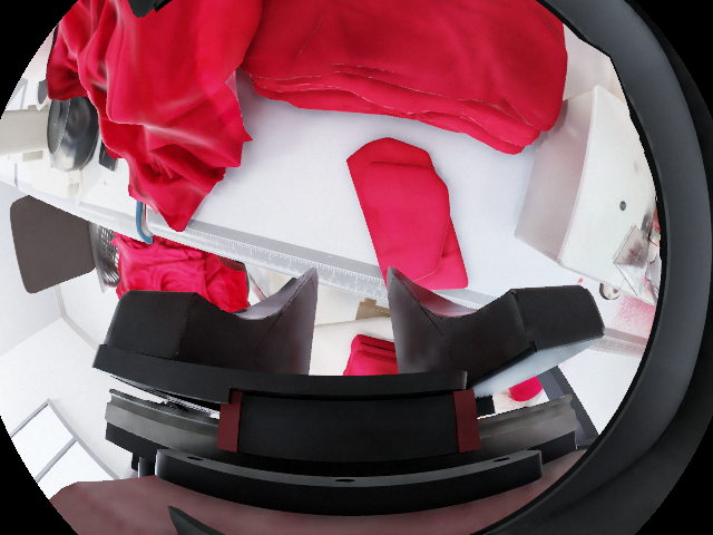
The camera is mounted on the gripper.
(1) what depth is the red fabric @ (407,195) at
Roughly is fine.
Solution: That's 23 cm.
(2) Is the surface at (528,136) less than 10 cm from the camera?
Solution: no
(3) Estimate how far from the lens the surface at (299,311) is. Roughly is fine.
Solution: About 10 cm.
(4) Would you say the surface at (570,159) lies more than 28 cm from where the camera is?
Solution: no
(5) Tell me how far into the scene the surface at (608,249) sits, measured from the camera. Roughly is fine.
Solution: Depth: 13 cm.
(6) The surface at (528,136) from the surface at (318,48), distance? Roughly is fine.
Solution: 18 cm or so.
